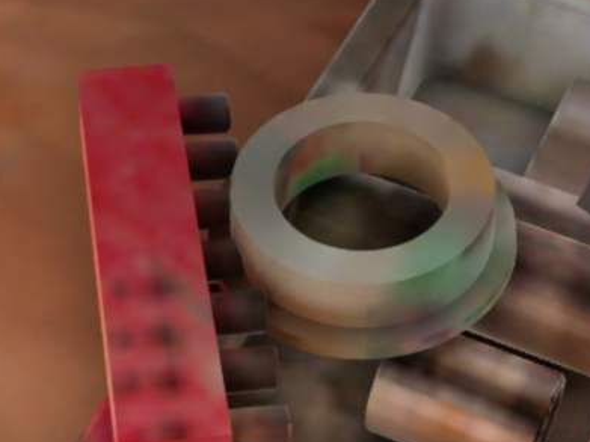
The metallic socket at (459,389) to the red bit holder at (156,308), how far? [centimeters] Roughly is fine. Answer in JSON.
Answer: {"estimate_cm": 4}
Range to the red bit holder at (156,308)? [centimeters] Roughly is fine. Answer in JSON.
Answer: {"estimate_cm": 22}
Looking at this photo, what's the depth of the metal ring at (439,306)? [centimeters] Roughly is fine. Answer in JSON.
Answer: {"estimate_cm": 22}
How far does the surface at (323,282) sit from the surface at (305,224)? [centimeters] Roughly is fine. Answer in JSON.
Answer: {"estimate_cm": 3}
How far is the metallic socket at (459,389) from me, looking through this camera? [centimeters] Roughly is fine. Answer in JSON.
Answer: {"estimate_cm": 22}
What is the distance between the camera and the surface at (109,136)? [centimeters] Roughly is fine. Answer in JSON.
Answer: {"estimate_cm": 24}
